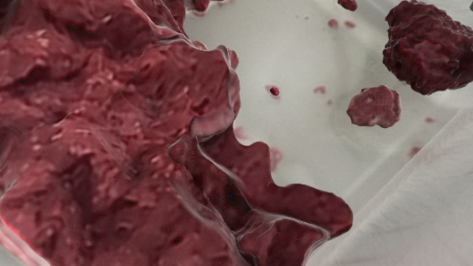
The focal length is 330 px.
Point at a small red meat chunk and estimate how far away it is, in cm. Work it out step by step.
Pixel: (363, 108)
Edges: (348, 106), (401, 106)
Apparent size = 401 - 348 = 53 px
True size: about 3.6 cm
Distance = focal length * true size / apparent size = 330 * 3.6 / 53 = 22.4 cm
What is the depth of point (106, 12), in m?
0.196
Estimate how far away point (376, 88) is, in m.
0.237
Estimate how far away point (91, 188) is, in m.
0.176
